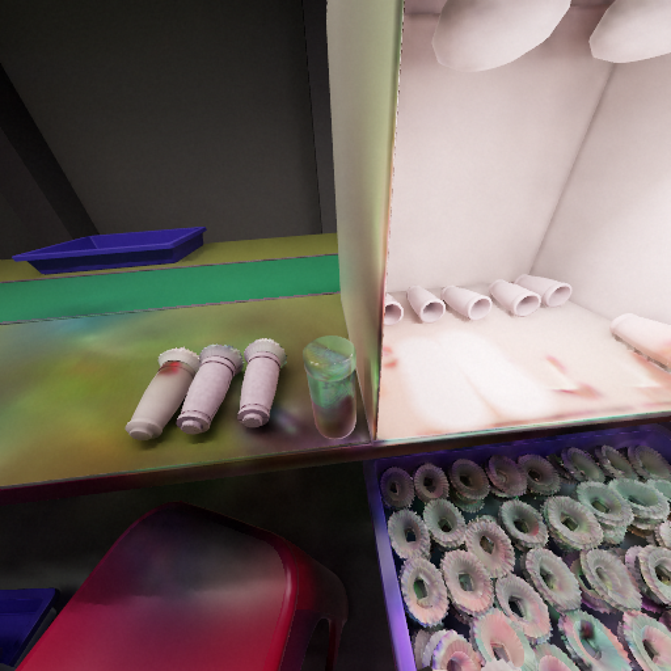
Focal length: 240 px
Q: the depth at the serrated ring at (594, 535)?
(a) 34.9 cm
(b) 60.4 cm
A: (a) 34.9 cm
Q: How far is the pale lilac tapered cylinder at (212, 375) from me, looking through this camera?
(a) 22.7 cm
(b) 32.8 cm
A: (b) 32.8 cm
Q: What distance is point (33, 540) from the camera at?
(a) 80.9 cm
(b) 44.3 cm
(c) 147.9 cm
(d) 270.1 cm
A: (a) 80.9 cm
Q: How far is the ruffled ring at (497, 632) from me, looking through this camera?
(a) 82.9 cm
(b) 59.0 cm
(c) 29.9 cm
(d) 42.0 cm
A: (c) 29.9 cm
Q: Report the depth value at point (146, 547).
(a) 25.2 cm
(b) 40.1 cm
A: (b) 40.1 cm
